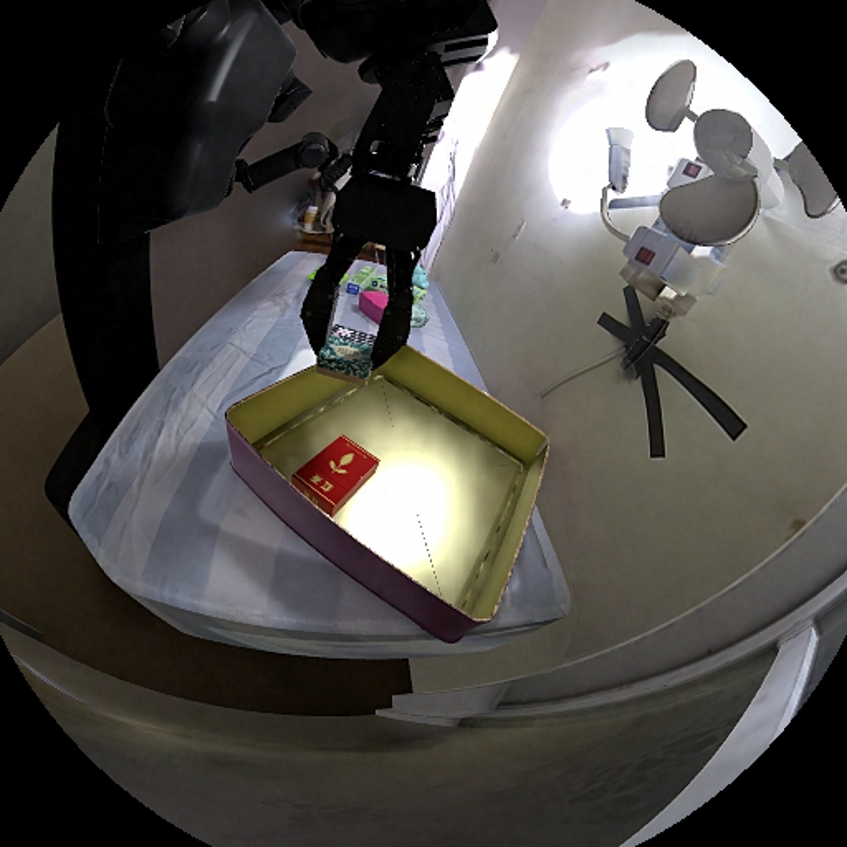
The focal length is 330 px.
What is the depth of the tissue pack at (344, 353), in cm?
32.4
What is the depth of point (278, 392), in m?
0.333
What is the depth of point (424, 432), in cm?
45.1
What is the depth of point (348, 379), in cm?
30.7
